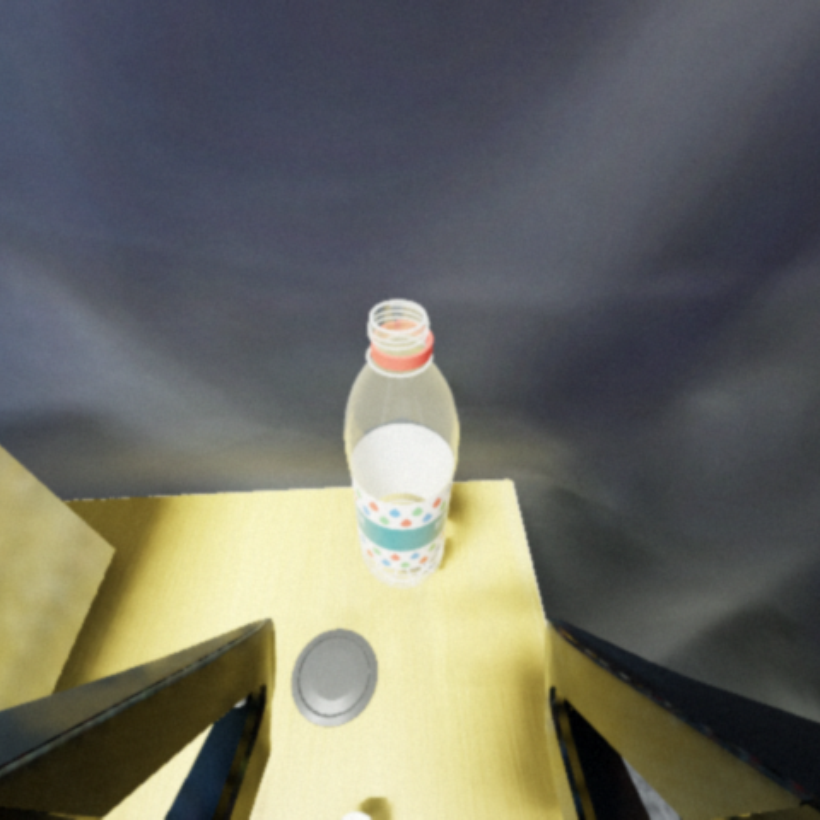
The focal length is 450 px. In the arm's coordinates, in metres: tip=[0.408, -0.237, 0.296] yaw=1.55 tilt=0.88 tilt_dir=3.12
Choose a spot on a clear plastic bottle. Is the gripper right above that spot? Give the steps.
Clear plastic bottle: at (393, 475)
Where the gripper would land: (412, 774)
Error right in the picture ~ -0.011 m
Error up in the picture ~ 0.110 m
Picture right, in the arm's axes = (cos(yaw), sin(yaw)) = (cos(1.55), sin(1.55)) = (0.021, 1.000)
Picture up, in the arm's axes = (-sin(yaw), cos(yaw)) = (-1.000, 0.021)
Move = error right * picture right + error up * picture up = -0.011 * (0.021, 1.000) + 0.110 * (-1.000, 0.021) = (-0.110, -0.009) m
New position = tip + move = (0.408, -0.237) + (-0.110, -0.009) = (0.298, -0.246) m
Length of the move = sqrt((-0.110)**2 + (-0.009)**2) = 0.110 m
Lined up (within 0.02 m)? 0.110 >= 0.02, so no
